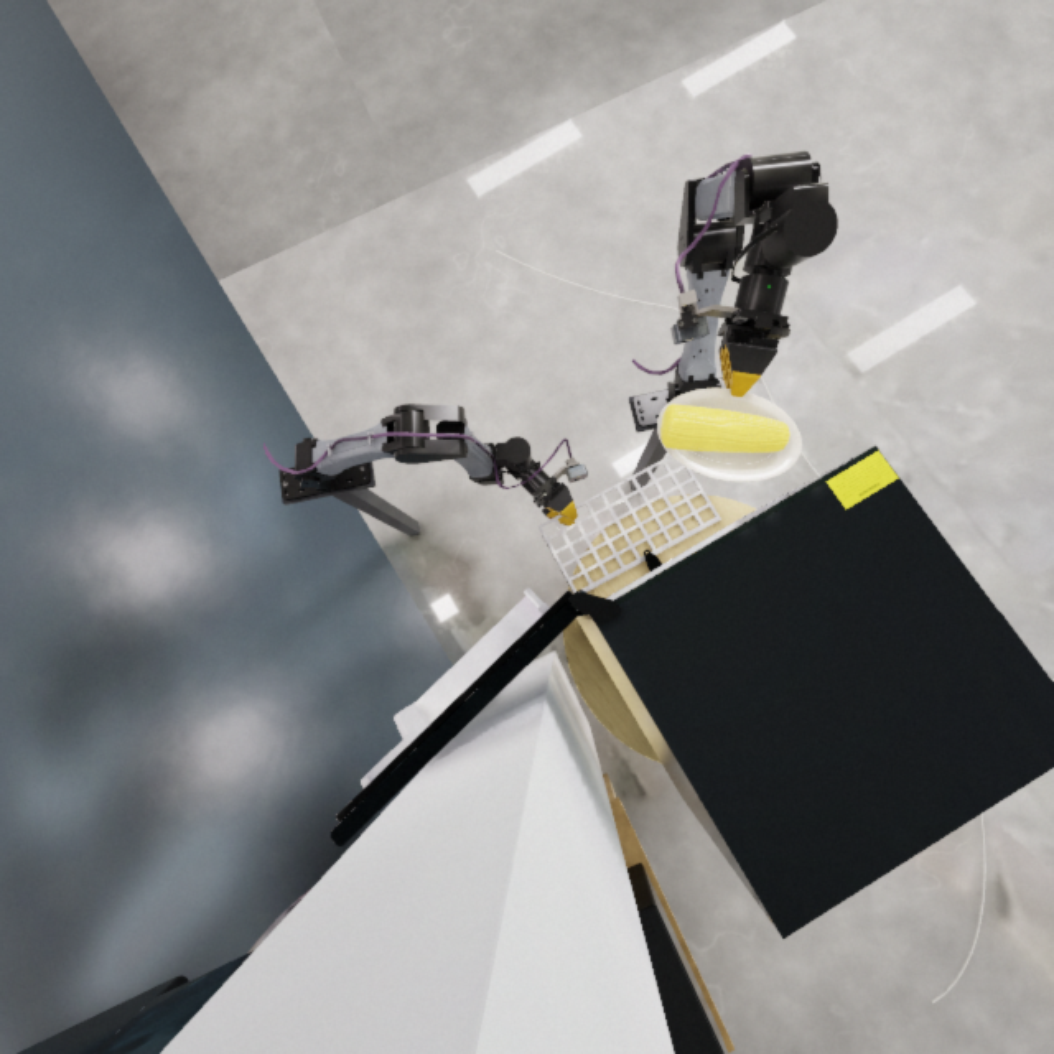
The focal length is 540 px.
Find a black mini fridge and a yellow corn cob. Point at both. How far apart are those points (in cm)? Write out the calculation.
Black mini fridge: at (829, 646), depth ≈ 62.8 cm
Yellow corn cob: at (712, 429), depth ≈ 66.3 cm
Difference in the image plane ≈ 28.9 cm
Depth difference = 66.3 - 62.8 = 3.5 cm
Straight-line distance = √(difference in the image plane² + depth difference²) = √(28.9² + 3.5²) = 29.1 cm
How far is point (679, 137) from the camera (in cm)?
210.6
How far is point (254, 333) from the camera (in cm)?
208.2
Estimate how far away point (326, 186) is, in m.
2.172
